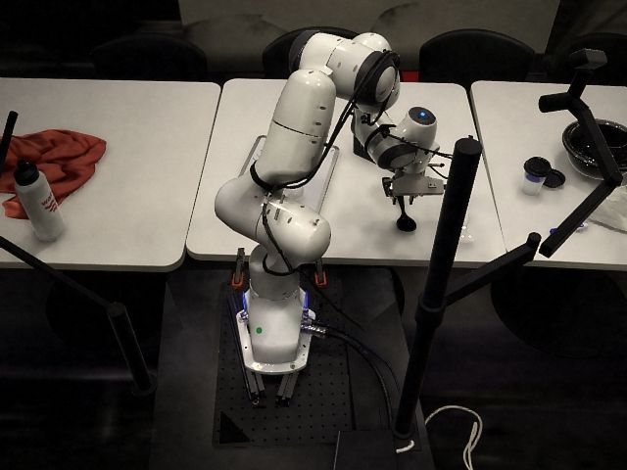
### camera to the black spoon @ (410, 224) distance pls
about 1.80 meters

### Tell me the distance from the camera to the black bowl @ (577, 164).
about 1.93 meters

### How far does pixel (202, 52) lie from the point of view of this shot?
about 2.38 meters

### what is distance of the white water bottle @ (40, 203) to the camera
about 1.67 meters

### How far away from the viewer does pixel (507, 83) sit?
about 2.34 meters

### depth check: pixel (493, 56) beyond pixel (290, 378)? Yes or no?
yes

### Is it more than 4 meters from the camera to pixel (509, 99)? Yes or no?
no

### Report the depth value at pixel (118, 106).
about 2.22 meters

